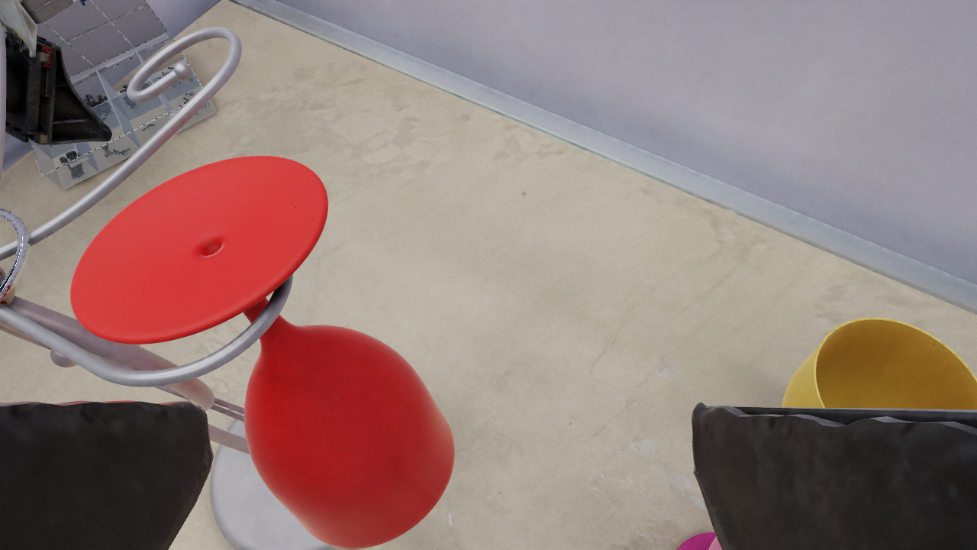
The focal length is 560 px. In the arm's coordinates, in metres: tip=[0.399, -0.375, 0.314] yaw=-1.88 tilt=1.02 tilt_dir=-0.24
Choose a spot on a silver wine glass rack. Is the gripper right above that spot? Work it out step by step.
Silver wine glass rack: at (69, 343)
Spot straight below the gripper: (527, 544)
Offset right in the image ≈ -0.117 m
Offset up in the image ≈ 0.032 m
Image right, in the arm's axes = (cos(yaw), sin(yaw)) = (cos(-1.88), sin(-1.88)) = (-0.304, -0.953)
Image up, in the arm's axes = (-sin(yaw), cos(yaw)) = (0.953, -0.304)
Move = offset right × image right + offset up × image up = -0.117 × (-0.304, -0.953) + 0.032 × (0.953, -0.304) = (0.066, 0.102) m
Goal = tip + move = (0.399, -0.375) + (0.066, 0.102) = (0.465, -0.273) m
Length of the move = √(0.066² + 0.102²) = 0.121 m
Lined up (within 0.02 m)? 0.121 ≥ 0.02, so no
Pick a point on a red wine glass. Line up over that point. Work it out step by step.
Red wine glass: at (349, 478)
Spot straight below the gripper: (527, 544)
Offset right in the image ≈ -0.059 m
Offset up in the image ≈ 0.007 m
Image right, in the arm's axes = (cos(yaw), sin(yaw)) = (cos(-1.88), sin(-1.88)) = (-0.304, -0.953)
Image up, in the arm's axes = (-sin(yaw), cos(yaw)) = (0.953, -0.304)
Move = offset right × image right + offset up × image up = -0.059 × (-0.304, -0.953) + 0.007 × (0.953, -0.304) = (0.025, 0.054) m
Goal = tip + move = (0.399, -0.375) + (0.025, 0.054) = (0.424, -0.321) m
Length of the move = √(0.025² + 0.054²) = 0.060 m
Lined up already (within 0.02 m)? 0.060 ≥ 0.02, so no
